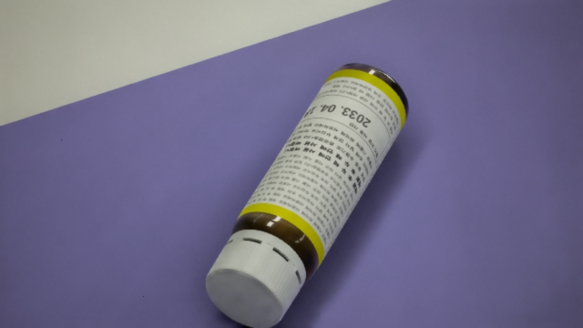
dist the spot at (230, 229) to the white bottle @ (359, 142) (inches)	1.6
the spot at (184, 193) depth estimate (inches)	22.7
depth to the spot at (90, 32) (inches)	24.3
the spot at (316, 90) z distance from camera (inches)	23.7
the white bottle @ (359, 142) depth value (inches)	22.1
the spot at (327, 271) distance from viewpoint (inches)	22.0
